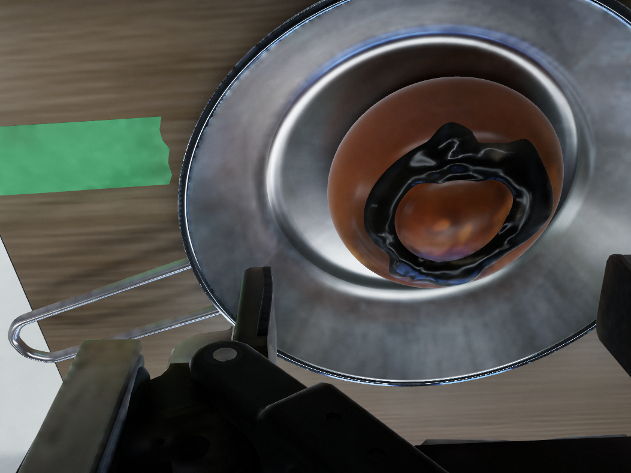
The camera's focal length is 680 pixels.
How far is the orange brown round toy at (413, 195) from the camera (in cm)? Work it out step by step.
True span: about 6.1 cm
Edges: (335, 229), (556, 134)
Span in pixels = sqrt((556 - 335)^2 + (229 - 134)^2) = 241 px
Distance from the camera = focal length * true span / span in pixels = 680 * 6.1 / 241 = 17.2 cm
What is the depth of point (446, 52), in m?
0.18
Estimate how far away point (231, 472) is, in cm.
11.9
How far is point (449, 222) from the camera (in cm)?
17.4
